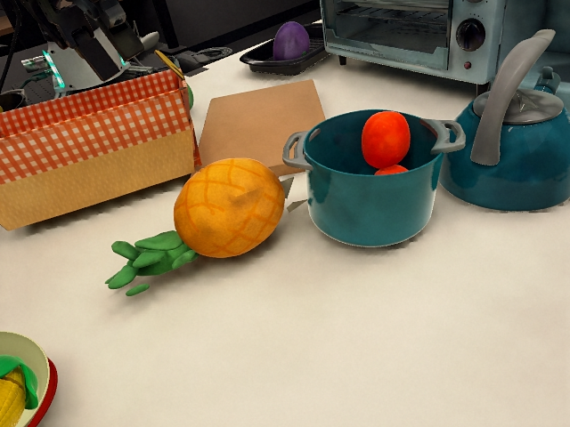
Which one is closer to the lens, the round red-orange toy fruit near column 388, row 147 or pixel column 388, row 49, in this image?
The round red-orange toy fruit near column 388, row 147
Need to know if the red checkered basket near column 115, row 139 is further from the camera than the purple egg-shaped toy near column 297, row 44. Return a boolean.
False
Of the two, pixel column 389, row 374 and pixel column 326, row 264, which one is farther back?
Pixel column 326, row 264
